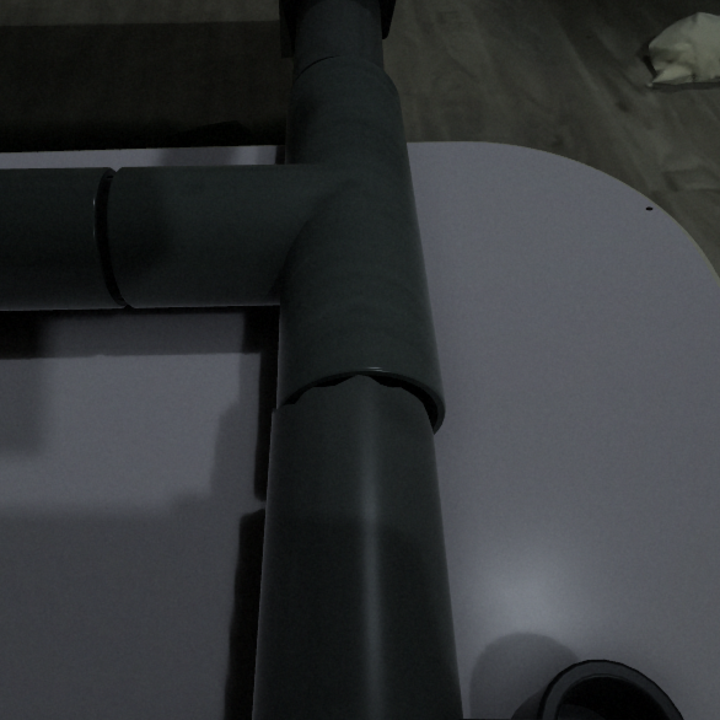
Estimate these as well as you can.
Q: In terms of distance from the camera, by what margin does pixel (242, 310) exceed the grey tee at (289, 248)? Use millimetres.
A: 23
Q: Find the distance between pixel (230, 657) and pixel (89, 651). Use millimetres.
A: 25
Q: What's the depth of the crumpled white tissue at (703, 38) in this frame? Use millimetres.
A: 712
